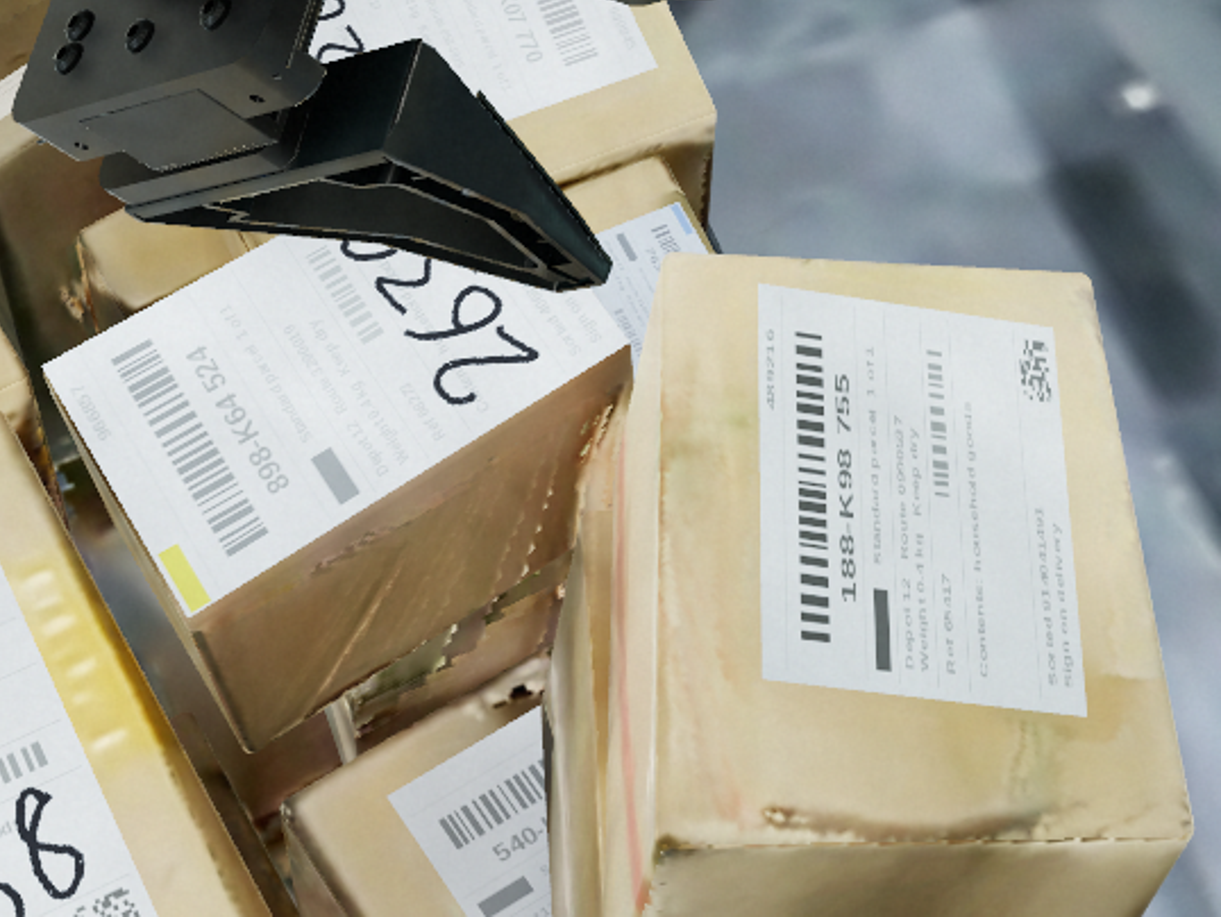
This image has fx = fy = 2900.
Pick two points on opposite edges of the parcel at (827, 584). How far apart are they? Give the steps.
Physical size ≈ 12.3 cm
Edge pixels: (611, 584), (1148, 584)
Apparent size = 1148 − 611 = 537 px
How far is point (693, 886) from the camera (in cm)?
57.3
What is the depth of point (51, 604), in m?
0.658
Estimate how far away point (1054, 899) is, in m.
0.589
